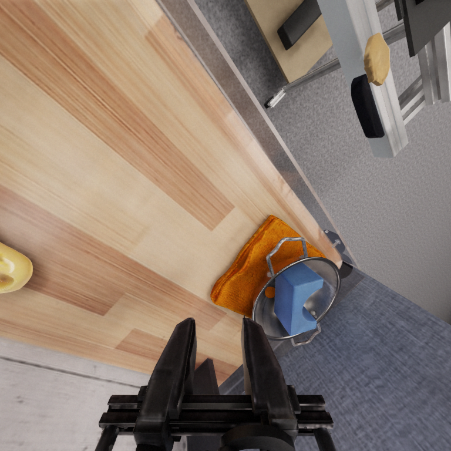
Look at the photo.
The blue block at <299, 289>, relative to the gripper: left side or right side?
right
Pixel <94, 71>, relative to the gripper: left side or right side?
left
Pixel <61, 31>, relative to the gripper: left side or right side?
left
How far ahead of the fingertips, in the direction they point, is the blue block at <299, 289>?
3.4 cm
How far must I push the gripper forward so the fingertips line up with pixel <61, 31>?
3.7 cm
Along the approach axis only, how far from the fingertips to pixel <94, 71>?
4.0 cm
